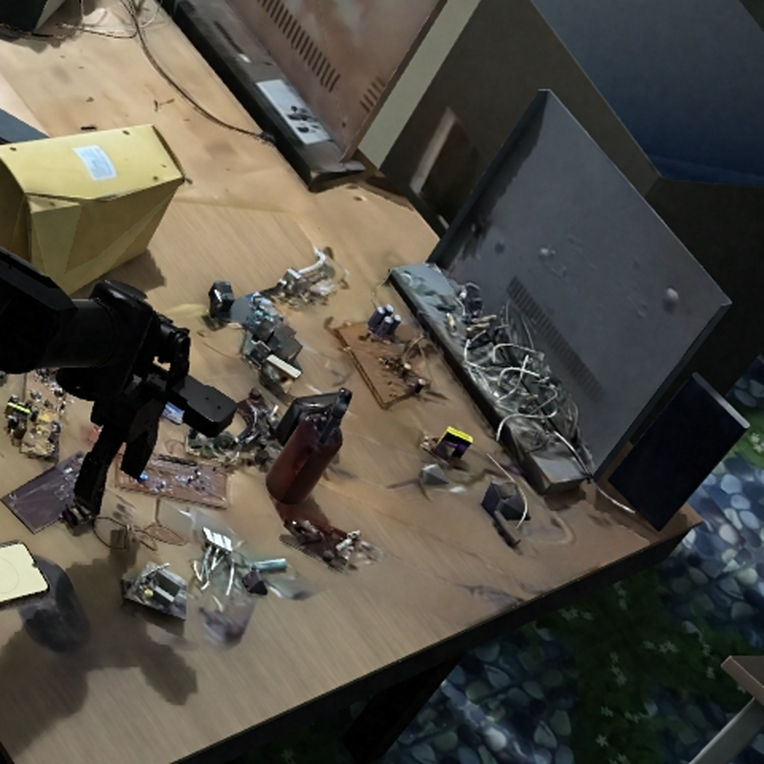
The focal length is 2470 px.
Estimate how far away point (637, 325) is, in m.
3.331
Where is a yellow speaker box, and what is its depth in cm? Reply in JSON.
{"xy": [109, 207], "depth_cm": 323.8}
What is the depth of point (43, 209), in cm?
317.4
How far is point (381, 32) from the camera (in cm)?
356.8
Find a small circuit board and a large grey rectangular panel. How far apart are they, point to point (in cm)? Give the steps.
Small circuit board: at (43, 441), depth ≈ 311.9 cm
Large grey rectangular panel: at (607, 280), depth ≈ 335.9 cm
Gap in the image plane ≈ 78.4 cm
Depth gap = 335.9 - 311.9 = 24.0 cm
Total distance = √(gap in the image plane² + depth gap²) = √(78.4² + 24.0²) = 82.0 cm
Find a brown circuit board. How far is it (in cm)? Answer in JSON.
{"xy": [175, 479], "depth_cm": 316.1}
